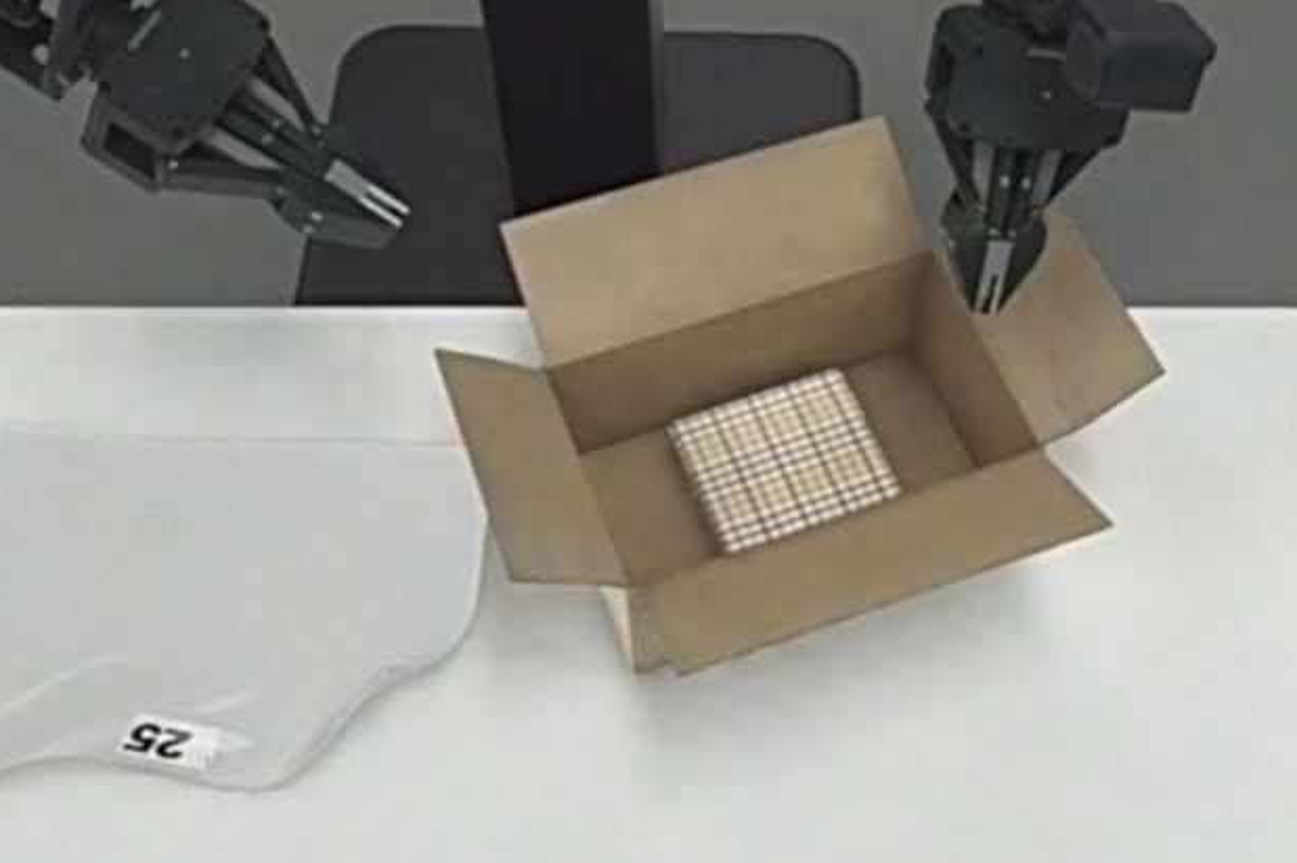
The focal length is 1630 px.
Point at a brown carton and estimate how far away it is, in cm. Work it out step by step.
Position in the image: (684, 262)
Opposite edges: (480, 488), (1107, 279)
Size in the image = √((1107 − 480)² + (488 − 279)²) = 661 px
Physical size ≈ 33.1 cm
Depth = focal length × physical size ÷ size in the image = 1630 × 33.1 ÷ 661 = 81.6 cm
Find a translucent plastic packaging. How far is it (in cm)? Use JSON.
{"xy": [133, 614], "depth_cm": 84.7}
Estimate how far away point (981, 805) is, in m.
0.812
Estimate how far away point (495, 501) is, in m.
0.732
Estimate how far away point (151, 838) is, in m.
0.792
